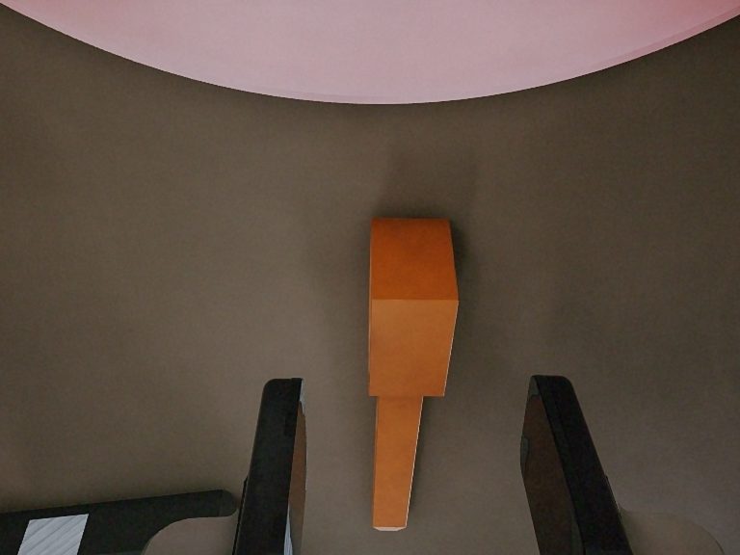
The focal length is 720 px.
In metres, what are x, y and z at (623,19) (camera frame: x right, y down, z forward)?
(0.039, -0.040, 0.111)

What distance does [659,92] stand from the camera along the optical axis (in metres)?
0.143

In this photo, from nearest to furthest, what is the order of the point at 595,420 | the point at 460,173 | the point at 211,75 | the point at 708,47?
the point at 211,75, the point at 708,47, the point at 460,173, the point at 595,420

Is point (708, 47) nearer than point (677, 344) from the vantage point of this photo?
Yes

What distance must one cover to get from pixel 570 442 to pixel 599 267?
8.1 centimetres

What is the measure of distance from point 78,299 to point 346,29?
0.109m

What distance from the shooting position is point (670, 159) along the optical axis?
15.4 centimetres

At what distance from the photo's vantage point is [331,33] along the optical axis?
0.118 meters

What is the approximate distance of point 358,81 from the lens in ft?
0.378

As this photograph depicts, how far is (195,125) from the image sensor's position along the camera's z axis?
5.84 inches

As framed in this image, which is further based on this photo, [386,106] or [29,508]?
[29,508]

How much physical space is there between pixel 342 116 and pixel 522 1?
0.146 ft

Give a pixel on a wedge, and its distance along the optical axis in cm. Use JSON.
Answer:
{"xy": [415, 330], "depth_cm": 15.4}

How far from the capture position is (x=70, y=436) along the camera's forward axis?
0.762 feet

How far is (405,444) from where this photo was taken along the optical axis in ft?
0.695

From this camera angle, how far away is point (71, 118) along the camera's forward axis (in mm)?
147

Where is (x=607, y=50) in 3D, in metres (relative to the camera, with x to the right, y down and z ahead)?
(0.036, -0.035, 0.110)

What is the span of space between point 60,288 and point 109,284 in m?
0.013
